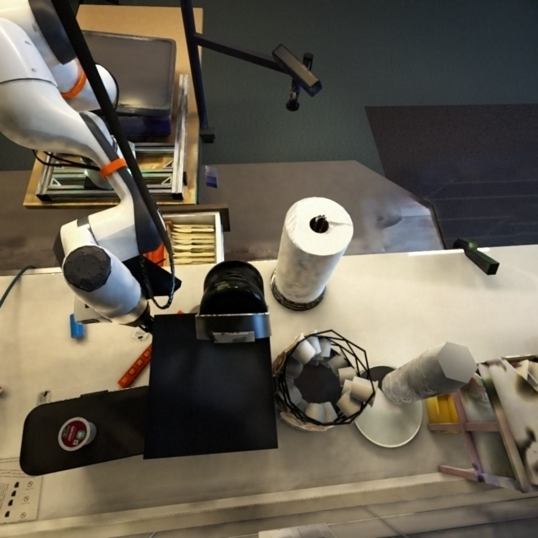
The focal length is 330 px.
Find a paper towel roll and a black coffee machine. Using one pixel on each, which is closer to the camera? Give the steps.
Paper towel roll: at (297, 269), depth ≈ 73.9 cm
Black coffee machine: at (202, 394), depth ≈ 53.8 cm
Compare the depths: 53.8 < 73.9
Answer: black coffee machine
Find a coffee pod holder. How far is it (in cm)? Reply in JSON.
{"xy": [324, 410], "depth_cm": 72.4}
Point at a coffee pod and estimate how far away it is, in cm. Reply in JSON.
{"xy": [306, 353], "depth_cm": 64.9}
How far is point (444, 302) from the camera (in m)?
0.985
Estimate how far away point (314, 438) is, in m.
0.811
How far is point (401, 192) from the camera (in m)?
2.261
